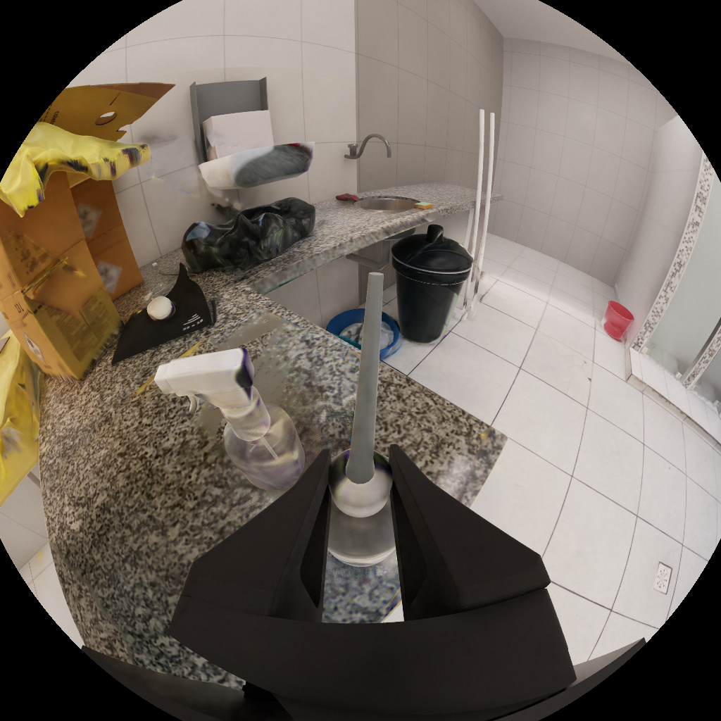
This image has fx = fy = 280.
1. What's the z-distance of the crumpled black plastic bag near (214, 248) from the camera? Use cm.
Close to 52.5 cm.
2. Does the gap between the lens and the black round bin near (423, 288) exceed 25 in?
Yes.
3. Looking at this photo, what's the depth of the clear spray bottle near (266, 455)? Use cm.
Maybe 18.8 cm.
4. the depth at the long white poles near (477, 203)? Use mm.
I'd say 1147 mm.
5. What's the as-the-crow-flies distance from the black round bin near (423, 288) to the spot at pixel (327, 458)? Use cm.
Straight line: 117.3 cm.
